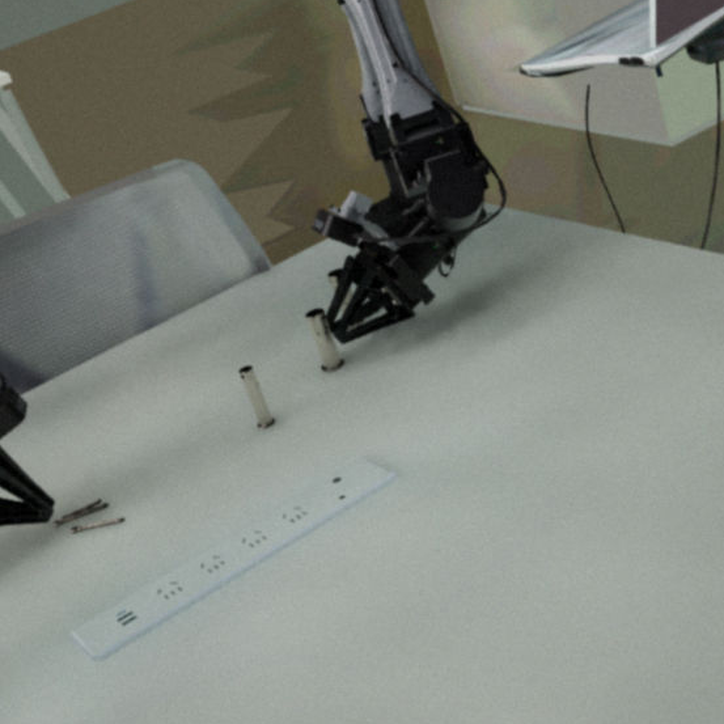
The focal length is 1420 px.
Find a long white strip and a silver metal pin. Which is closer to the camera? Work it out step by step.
Long white strip: at (203, 570), depth ≈ 118.8 cm
Silver metal pin: at (327, 350), depth ≈ 148.3 cm
Depths: 118.8 < 148.3
Closer to the camera: long white strip
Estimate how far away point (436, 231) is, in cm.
149.2
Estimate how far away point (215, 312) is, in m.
1.75
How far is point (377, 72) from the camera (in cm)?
151.7
